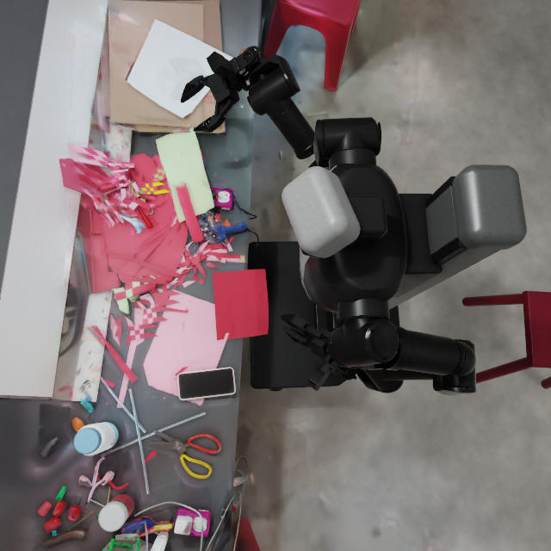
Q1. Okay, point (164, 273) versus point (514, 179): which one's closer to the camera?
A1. point (514, 179)

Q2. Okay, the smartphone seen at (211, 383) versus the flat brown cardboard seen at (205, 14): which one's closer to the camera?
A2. smartphone

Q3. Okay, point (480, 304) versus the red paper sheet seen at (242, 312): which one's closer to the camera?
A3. red paper sheet seen at (242, 312)

